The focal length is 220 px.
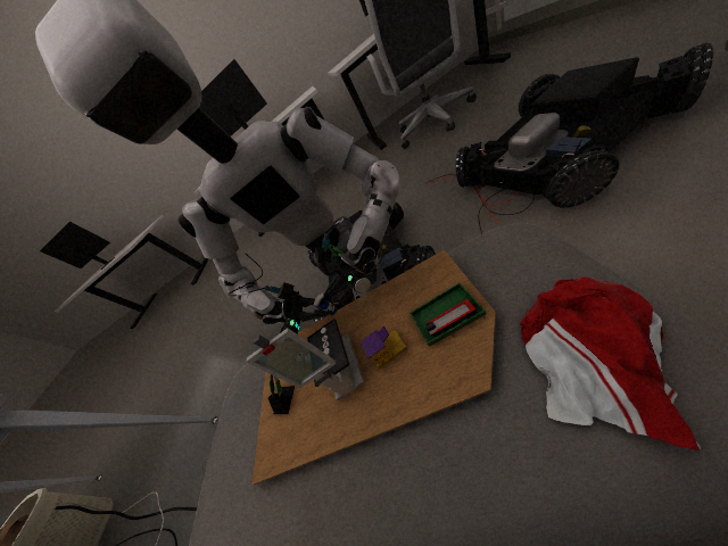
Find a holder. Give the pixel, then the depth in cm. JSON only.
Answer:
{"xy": [281, 404], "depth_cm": 52.1}

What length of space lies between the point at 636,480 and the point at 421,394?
0.27m

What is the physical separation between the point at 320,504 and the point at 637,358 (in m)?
0.56

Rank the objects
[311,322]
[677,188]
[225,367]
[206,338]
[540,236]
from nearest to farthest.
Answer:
[540,236], [677,188], [311,322], [225,367], [206,338]

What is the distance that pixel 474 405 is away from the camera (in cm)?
37.3

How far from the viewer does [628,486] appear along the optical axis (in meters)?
0.27

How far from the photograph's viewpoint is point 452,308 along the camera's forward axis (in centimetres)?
45.0

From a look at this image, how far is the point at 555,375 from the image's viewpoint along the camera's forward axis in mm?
332

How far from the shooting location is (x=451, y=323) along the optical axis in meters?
0.43

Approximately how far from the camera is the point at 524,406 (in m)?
0.34

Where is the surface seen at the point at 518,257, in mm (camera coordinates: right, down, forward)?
(357, -36, 500)

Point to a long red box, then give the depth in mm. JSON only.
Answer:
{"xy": [470, 312], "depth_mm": 427}

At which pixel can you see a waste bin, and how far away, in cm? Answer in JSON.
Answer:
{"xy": [378, 353], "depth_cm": 43.9}

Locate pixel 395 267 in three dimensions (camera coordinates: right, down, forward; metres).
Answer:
(0.142, -0.023, 0.980)

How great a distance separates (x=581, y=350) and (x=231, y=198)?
2.350 feet

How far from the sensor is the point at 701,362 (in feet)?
0.97

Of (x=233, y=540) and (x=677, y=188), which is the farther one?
(x=677, y=188)

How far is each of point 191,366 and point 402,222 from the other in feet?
6.31

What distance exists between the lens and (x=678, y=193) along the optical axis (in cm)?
72.0

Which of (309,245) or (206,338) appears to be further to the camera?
(206,338)

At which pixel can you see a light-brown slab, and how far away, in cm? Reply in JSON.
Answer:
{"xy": [309, 437], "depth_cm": 46.5}

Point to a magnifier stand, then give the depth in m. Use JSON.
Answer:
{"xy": [333, 370], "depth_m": 0.453}
